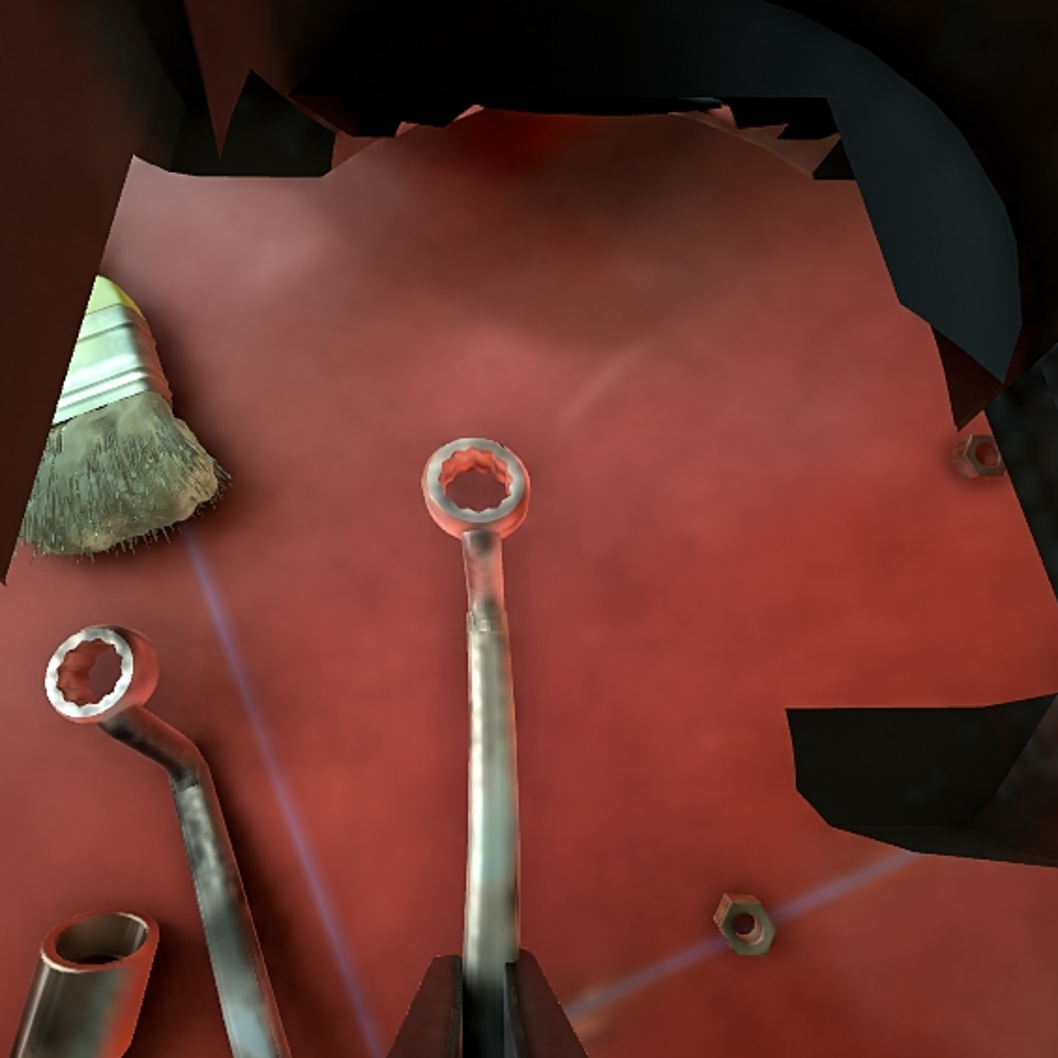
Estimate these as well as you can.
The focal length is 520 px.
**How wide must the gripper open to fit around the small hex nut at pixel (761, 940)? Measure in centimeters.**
Roughly 1.0cm.

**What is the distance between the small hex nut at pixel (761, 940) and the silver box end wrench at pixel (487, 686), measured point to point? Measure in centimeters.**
It comes to 8.4cm.

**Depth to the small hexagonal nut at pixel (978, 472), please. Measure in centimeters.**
Somewhere near 12.2cm.

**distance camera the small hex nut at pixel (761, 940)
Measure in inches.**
Roughly 4.3in.

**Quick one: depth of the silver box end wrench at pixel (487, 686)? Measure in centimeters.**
Estimated at 9.3cm.

